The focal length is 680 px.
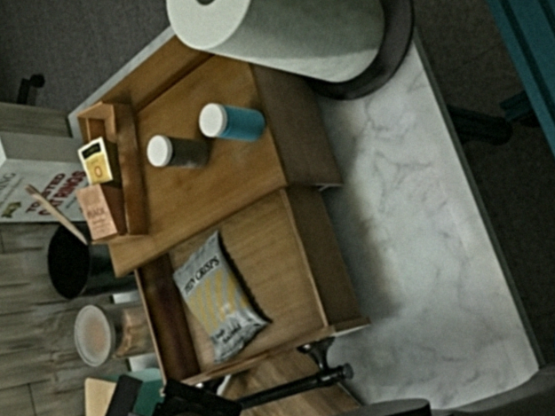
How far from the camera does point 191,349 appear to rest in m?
1.155

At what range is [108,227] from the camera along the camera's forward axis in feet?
3.430

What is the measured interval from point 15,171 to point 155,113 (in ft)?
0.877

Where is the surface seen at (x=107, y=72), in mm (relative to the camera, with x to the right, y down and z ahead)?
(-630, -505, 2537)

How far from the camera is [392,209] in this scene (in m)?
0.960

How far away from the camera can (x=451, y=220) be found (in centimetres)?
90.2

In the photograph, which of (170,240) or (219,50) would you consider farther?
(170,240)

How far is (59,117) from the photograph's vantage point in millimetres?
1472

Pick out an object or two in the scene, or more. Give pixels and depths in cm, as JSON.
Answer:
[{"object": "blue container", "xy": [253, 124], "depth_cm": 90.7}, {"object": "pink box", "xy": [96, 210], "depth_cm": 104.8}, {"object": "wooden caddy", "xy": [115, 120], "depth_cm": 108.1}]

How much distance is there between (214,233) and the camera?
112.2 cm

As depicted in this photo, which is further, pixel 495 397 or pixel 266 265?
pixel 266 265

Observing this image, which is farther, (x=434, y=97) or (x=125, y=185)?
(x=125, y=185)

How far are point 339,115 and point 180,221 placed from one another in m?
0.287

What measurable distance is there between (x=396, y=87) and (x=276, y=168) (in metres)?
0.209

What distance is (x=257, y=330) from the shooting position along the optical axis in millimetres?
1051

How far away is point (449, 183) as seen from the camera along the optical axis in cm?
90.4

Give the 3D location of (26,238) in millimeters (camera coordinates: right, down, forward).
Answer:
(-477, 57, 1296)

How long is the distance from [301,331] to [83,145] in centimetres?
53.1
